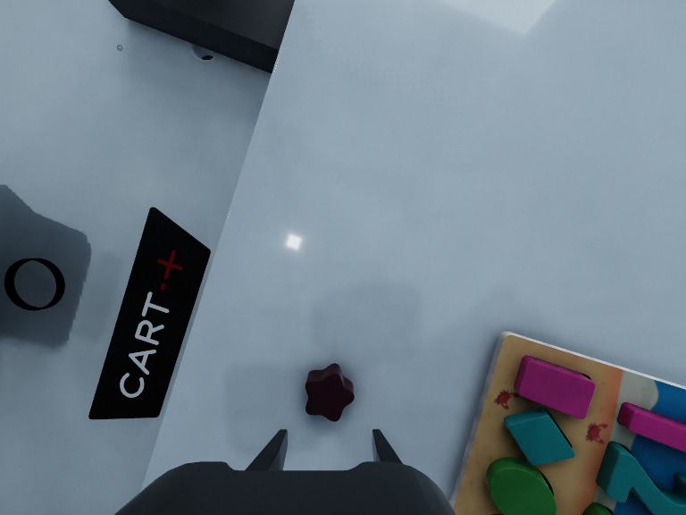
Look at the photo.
How far is the point at <280, 434> from me, looking through this camera?
113 mm
Straight-line distance, the point at <466, 375> to the teal number at <621, 477>?
78 mm
For the log: distance between the magenta rectangle block at <564, 381> and the magenta number at <665, 429>?
43 mm
